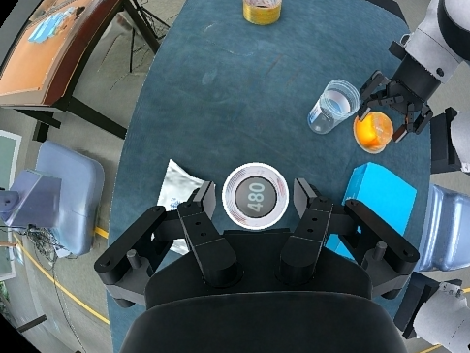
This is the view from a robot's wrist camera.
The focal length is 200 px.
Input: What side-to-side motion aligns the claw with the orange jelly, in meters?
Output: 0.22 metres to the right
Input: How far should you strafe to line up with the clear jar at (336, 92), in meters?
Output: 0.14 metres to the right
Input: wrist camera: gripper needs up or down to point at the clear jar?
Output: up
